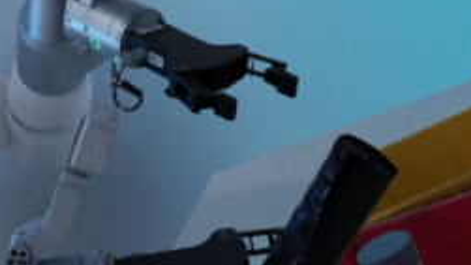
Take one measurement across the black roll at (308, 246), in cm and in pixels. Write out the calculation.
Physical size ≈ 4.6 cm
Edge pixels: (282, 231), (338, 264)
Size in pixels = √((338 − 282)² + (264 − 231)²) = 65 px
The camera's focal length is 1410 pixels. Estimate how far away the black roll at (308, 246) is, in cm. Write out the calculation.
Distance = focal length × physical size / size in pixels = 1410 × 4.6 / 65 = 99.8 cm
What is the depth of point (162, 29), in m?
1.26
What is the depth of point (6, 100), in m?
1.57
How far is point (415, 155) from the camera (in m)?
1.46
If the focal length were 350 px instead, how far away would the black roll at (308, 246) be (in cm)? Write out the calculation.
Distance = focal length × physical size / size in pixels = 350 × 4.6 / 65 = 24.8 cm
